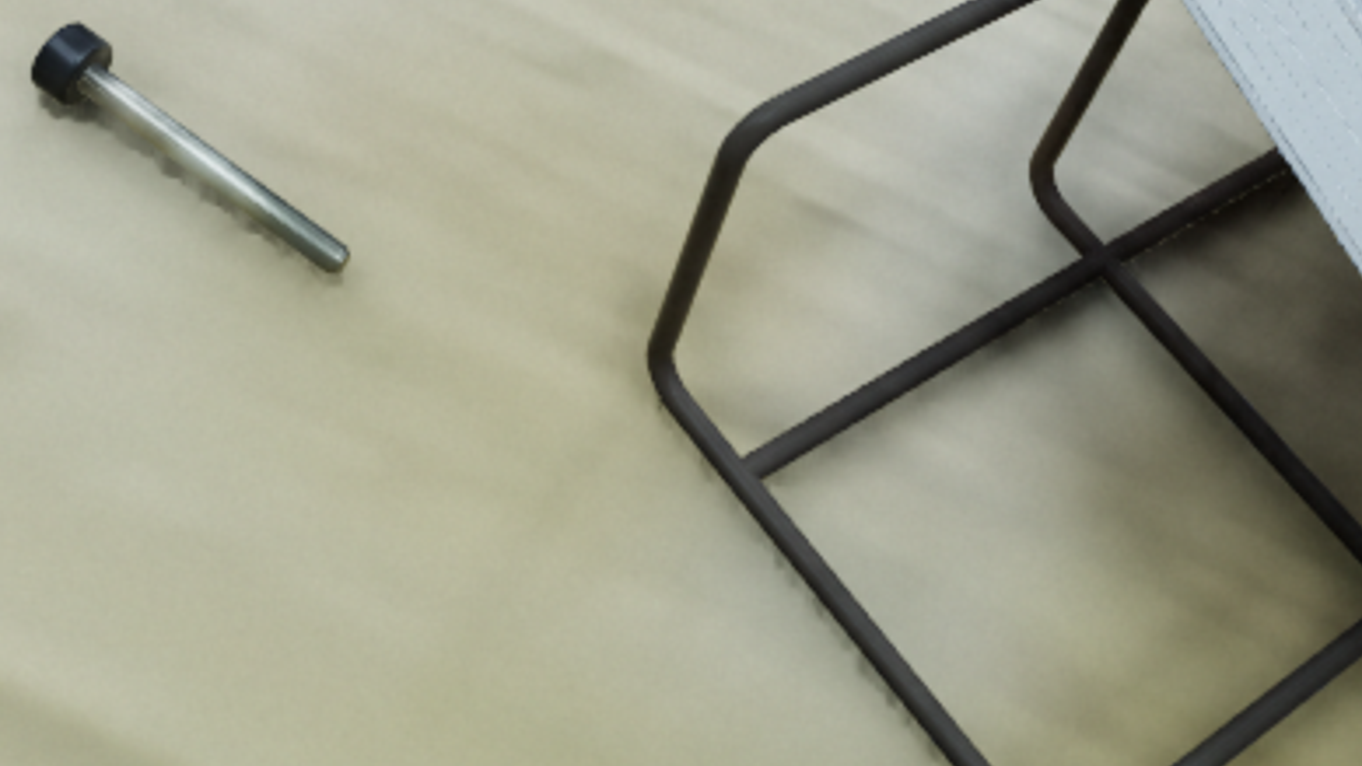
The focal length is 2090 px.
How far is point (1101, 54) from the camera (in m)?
0.269
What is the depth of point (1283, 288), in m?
0.296
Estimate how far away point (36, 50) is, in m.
0.268
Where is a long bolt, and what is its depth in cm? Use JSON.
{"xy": [64, 64], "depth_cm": 25.6}
